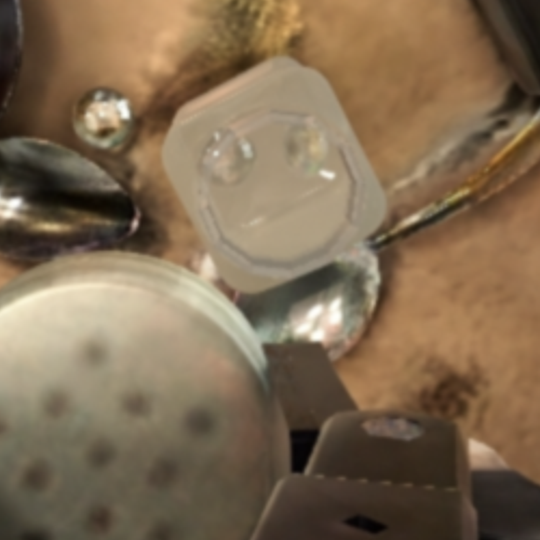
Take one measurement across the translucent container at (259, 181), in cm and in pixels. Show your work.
Actual span ≈ 4.1 cm
Opposite edges: (190, 217), (354, 133)
Apparent span = √((354 − 190)² + (217 − 133)²) = 184 px
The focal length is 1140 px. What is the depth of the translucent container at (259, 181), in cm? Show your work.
Distance from the camera = focal length × actual span ÷ apparent span = 1140 × 4.1 ÷ 184 = 25.4 cm
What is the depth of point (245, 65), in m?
0.337
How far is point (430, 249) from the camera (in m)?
0.347
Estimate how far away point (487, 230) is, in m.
0.345
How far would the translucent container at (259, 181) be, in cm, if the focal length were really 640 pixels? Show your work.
Distance from the camera = focal length × actual span ÷ apparent span = 640 × 4.1 ÷ 184 = 14.3 cm
